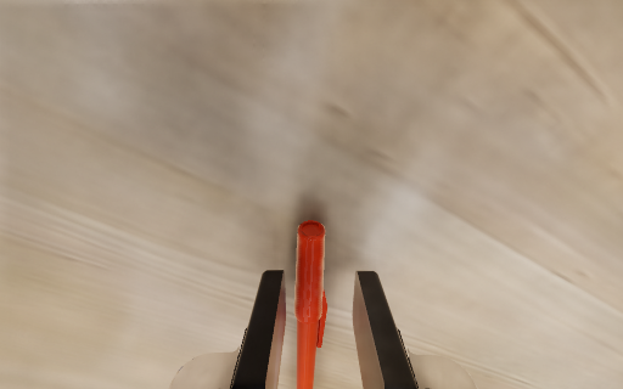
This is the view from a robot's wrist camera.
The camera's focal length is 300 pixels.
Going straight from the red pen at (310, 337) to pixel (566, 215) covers 9.0 cm.
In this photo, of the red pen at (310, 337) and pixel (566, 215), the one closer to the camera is pixel (566, 215).
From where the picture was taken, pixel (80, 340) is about 12.7 cm away.
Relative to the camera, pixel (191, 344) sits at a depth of 12.8 cm.
